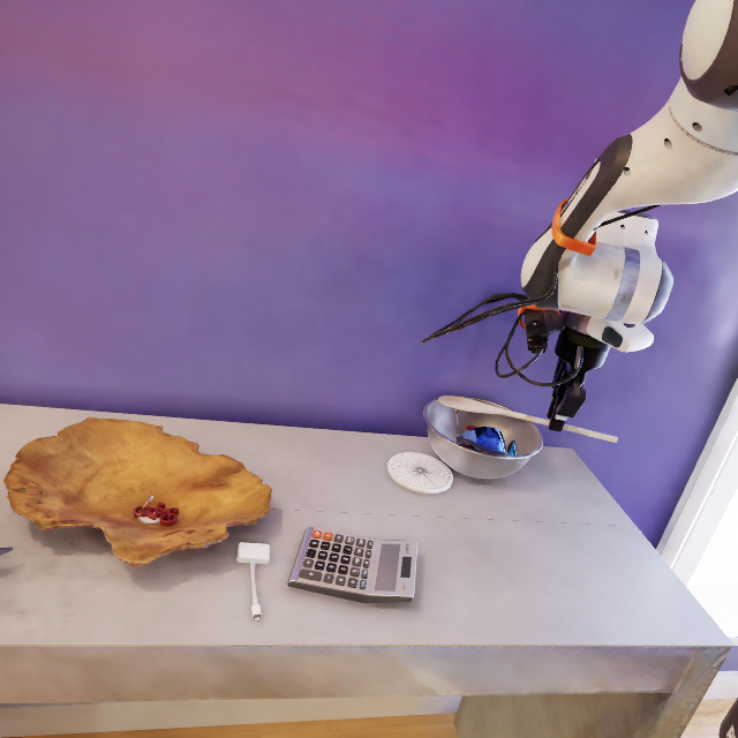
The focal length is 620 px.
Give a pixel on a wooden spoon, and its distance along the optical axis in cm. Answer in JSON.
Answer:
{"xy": [469, 404], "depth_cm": 106.4}

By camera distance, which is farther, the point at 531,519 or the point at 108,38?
the point at 531,519

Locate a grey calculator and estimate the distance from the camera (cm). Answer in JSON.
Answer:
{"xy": [330, 564], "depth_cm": 73.6}

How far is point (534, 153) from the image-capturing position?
932 mm

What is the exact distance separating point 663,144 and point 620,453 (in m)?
0.765

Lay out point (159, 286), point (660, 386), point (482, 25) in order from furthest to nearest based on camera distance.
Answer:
1. point (660, 386)
2. point (159, 286)
3. point (482, 25)

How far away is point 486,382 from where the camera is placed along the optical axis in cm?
109.5

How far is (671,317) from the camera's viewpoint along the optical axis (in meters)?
1.107

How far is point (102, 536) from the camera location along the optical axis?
2.405 ft

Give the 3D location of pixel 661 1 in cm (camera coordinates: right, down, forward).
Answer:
(41.0, -51.5, 87.1)

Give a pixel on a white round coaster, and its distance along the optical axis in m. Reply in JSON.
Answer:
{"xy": [423, 479], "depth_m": 0.957}

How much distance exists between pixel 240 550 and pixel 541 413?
2.087ft

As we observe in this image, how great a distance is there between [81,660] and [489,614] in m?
0.442

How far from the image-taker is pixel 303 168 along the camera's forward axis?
0.881 metres

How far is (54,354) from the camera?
3.058 feet

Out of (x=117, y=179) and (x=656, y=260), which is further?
(x=117, y=179)

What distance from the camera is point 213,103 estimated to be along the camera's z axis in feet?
2.702

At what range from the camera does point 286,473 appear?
0.918 m

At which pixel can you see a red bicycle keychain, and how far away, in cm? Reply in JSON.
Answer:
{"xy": [150, 517], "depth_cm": 75.6}

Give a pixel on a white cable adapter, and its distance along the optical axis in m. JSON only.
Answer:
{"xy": [263, 556], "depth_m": 0.741}

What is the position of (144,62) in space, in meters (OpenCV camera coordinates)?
(-0.285, -0.389, 0.789)

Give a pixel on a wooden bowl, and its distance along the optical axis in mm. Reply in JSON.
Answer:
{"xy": [68, 471], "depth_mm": 788}

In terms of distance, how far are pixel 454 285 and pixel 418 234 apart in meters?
0.107
